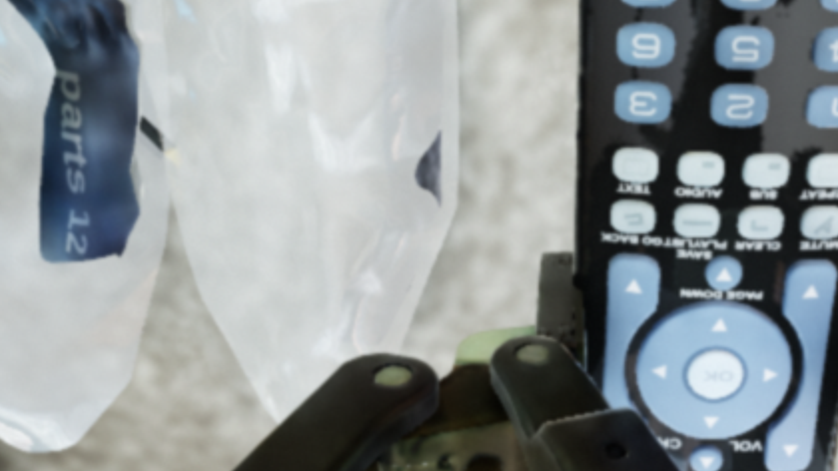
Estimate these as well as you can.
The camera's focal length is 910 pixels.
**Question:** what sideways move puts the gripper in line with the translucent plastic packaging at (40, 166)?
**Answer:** 162 millimeters to the left.

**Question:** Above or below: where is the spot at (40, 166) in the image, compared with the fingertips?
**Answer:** In the image, the spot at (40, 166) is above the fingertips.

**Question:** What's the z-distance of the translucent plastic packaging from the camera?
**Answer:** The translucent plastic packaging sits about 241 millimeters away.

